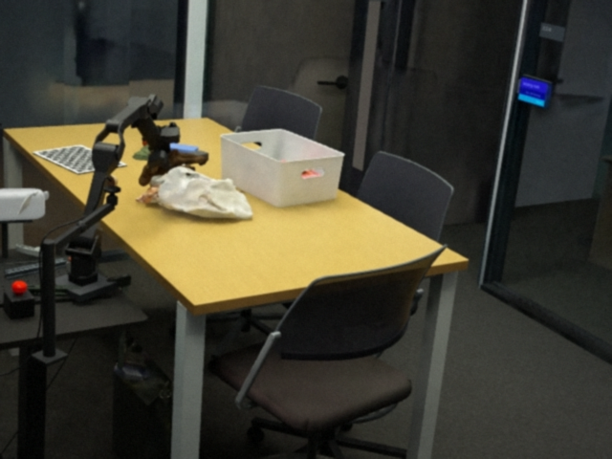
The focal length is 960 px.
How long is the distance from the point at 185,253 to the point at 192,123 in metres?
1.567

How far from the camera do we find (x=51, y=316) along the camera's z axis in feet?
7.755

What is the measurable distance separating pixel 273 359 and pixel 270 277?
23.2 centimetres

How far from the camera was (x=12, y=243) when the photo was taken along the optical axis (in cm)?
401.8

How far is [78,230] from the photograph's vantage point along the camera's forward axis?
2.374m

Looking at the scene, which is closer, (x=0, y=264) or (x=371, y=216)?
(x=0, y=264)

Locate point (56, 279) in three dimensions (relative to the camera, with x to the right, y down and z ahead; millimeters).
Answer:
(-727, 147, 2800)

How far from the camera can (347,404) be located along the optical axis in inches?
98.02

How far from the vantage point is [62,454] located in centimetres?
352.6

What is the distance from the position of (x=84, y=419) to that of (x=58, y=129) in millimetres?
1185

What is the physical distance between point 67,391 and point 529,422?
6.320 ft

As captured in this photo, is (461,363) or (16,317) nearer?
(16,317)

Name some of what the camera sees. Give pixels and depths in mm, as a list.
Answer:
- white basket (287, 190): 3221 mm
- white carrier bag (183, 194): 3043 mm
- stop button (13, 303): 2583 mm
- chair (284, 379): 2590 mm

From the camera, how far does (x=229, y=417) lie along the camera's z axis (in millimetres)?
3864

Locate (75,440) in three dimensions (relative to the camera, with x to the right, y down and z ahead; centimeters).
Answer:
(-87.2, 79.6, 362.0)

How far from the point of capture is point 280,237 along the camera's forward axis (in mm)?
2972

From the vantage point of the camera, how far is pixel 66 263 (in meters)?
2.973

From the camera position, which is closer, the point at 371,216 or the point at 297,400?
the point at 297,400
